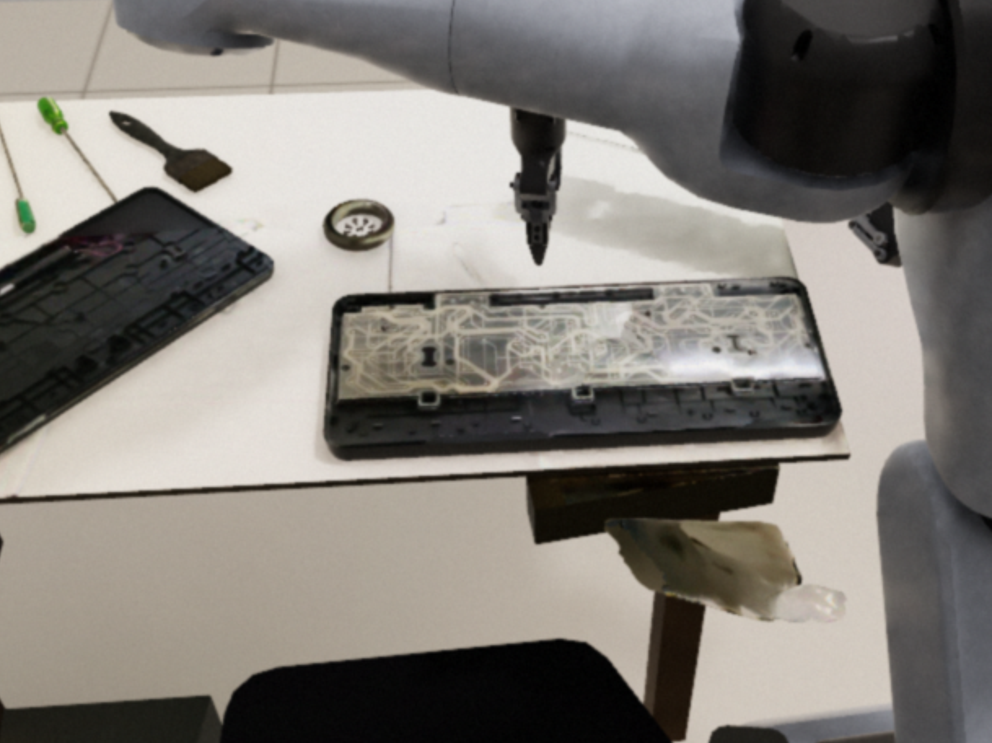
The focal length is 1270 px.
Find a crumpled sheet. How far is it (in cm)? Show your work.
Pixel: (714, 553)
Edge pixels: (724, 610), (726, 521)
Span in the image = sqrt((726 - 724)**2 + (610 - 521)**2) = 89 px
True span ~ 8.0 cm
Distance from the camera = focal length * true span / span in the image = 1270 * 8.0 / 89 = 114.2 cm
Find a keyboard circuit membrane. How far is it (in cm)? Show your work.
Pixel: (684, 318)
Edge pixels: (342, 353), (806, 332)
Span in the image = sqrt((806 - 342)**2 + (353 - 332)**2) = 464 px
True span ~ 42.9 cm
Distance from the camera = focal length * true span / span in the image = 1270 * 42.9 / 464 = 117.4 cm
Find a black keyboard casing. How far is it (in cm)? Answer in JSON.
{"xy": [631, 422], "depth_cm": 111.4}
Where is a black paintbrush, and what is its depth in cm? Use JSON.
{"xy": [197, 165], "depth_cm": 135.4}
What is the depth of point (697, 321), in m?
1.195
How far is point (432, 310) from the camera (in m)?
1.200
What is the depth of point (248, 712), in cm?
123.2
